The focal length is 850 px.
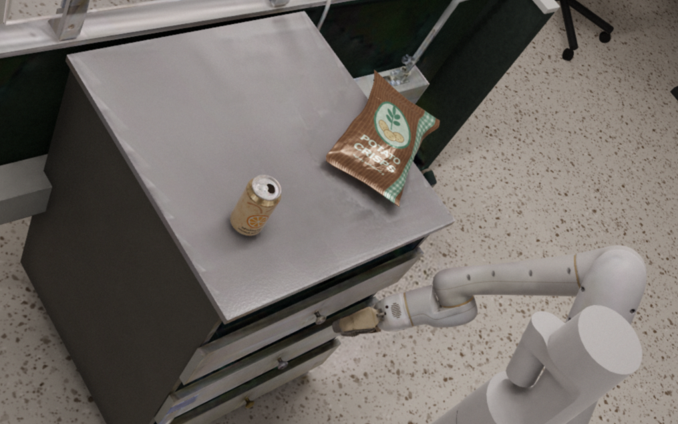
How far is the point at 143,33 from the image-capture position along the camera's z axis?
5.805ft

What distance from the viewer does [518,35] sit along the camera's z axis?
2.577 m

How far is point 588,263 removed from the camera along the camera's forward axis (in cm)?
171.7

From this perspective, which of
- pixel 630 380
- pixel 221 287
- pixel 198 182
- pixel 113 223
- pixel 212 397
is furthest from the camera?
pixel 630 380

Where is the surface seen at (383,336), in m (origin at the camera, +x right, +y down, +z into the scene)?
(0.140, 0.389, 2.648)

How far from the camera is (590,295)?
155.9 cm

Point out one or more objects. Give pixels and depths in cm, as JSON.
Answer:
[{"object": "gold can", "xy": [258, 205], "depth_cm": 151.4}, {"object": "brown chip bag", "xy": [388, 154], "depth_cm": 177.4}]

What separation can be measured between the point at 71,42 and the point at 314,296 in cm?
69.6

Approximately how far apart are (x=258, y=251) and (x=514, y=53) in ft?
4.460

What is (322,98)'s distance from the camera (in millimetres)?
1889

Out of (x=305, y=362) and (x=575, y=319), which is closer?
(x=575, y=319)

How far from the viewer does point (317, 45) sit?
1982 millimetres

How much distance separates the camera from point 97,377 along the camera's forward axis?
2048 mm

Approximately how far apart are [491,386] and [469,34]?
5.031 ft

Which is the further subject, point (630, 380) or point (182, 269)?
point (630, 380)

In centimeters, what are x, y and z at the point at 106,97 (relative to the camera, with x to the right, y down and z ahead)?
(-44.7, -21.9, 164.5)

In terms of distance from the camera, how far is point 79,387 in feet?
7.155

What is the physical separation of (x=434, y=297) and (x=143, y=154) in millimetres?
697
